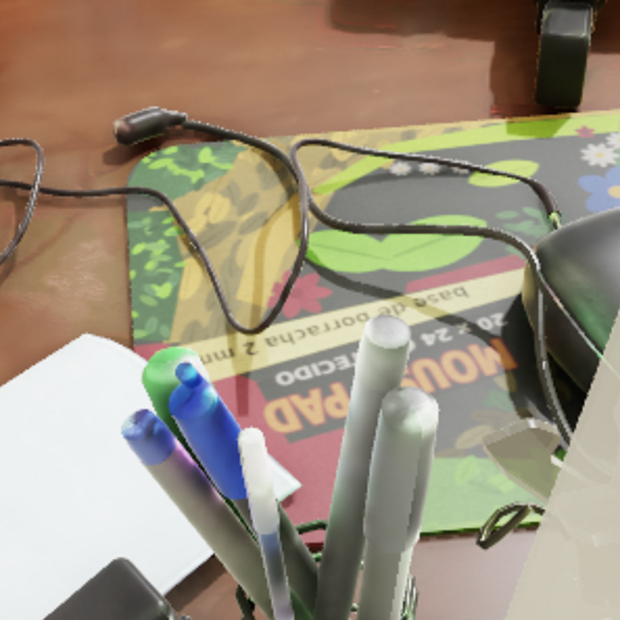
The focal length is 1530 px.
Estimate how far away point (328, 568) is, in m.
0.342
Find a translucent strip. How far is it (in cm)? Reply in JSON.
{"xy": [585, 570], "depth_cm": 31.9}
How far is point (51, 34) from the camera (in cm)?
64.2
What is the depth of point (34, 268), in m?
0.542
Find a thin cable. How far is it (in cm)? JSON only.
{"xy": [541, 195], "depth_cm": 55.0}
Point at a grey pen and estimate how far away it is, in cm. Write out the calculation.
Location: (403, 441)
Opposite edges: (365, 513), (421, 522)
Apparent span = sqrt((421 - 365)^2 + (522 - 513)^2) = 57 px
True span ≈ 1.1 cm
Depth = focal length * true span / apparent span = 1530 * 1.1 / 57 = 29.5 cm
